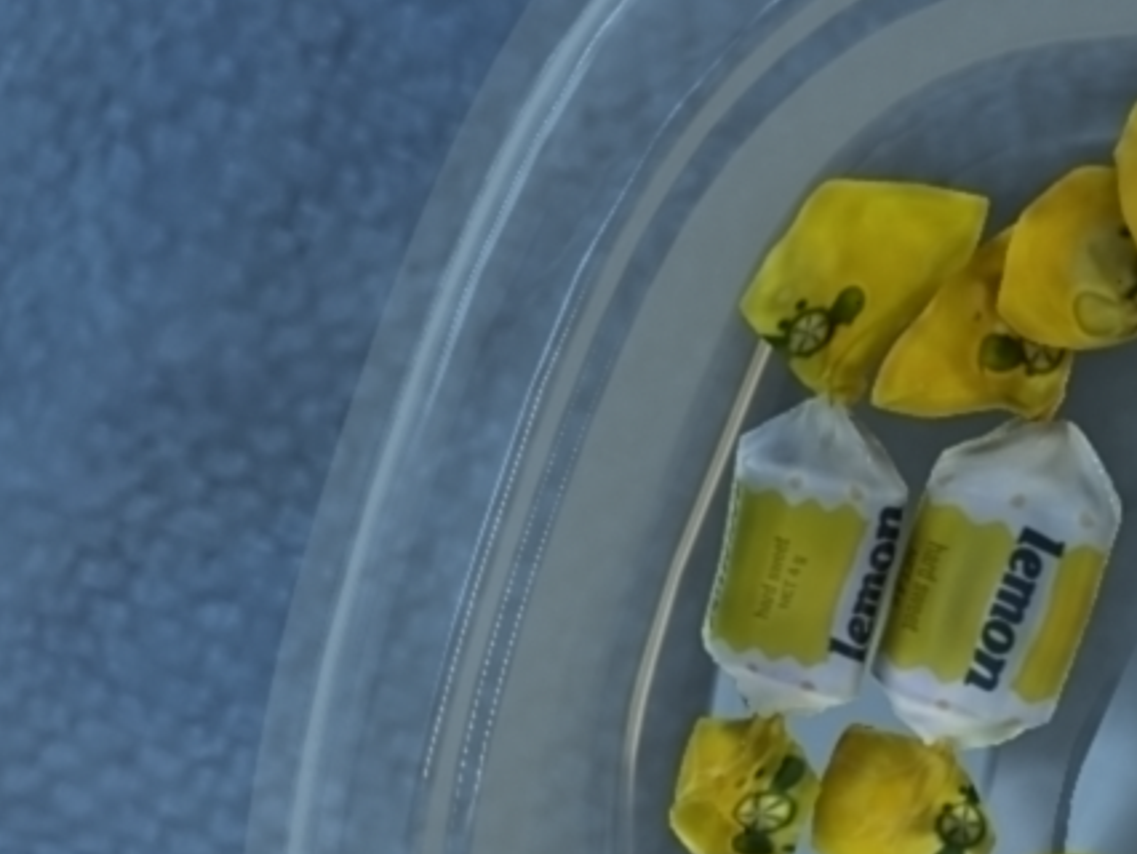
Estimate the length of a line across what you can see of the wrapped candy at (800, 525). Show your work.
Real size ≈ 1.4 cm
Edge pixels: (729, 507), (896, 551)
Size in pixels = √((896 − 729)² + (551 − 507)²) = 173 px
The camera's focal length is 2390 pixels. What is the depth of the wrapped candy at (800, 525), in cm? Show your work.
Distance = focal length × real size / size in pixels = 2390 × 1.4 / 173 = 19.3 cm
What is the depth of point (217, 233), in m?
0.202
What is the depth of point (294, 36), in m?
0.198
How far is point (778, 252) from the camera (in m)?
0.195
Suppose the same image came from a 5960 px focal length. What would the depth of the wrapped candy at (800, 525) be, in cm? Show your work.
Distance = focal length × real size / size in pixels = 5960 × 1.4 / 173 = 48.2 cm
